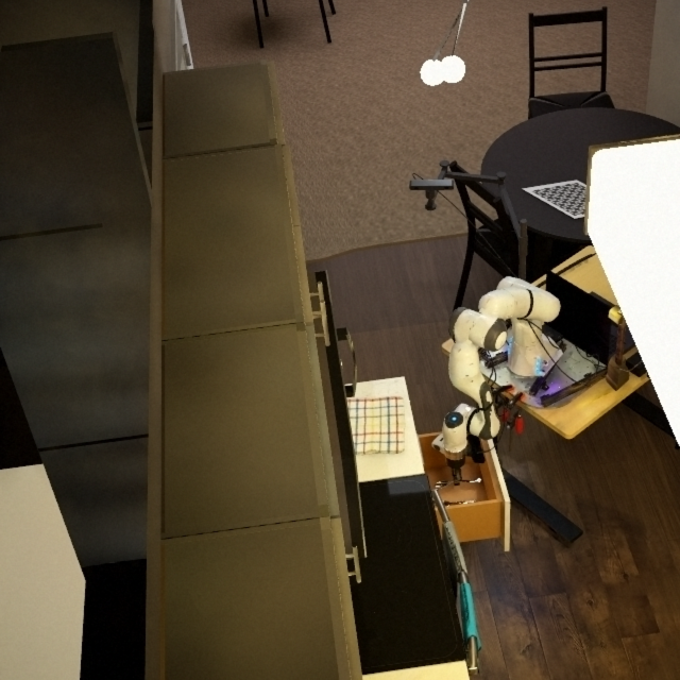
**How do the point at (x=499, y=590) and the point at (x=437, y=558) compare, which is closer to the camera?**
It's the point at (x=437, y=558).

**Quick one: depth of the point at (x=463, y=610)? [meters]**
3.91 m or so.

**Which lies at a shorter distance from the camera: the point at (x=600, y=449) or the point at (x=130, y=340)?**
The point at (x=130, y=340) is closer to the camera.

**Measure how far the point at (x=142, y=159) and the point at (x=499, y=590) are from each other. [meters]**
approx 2.28 m

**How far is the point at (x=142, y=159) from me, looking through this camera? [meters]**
3.90 m.

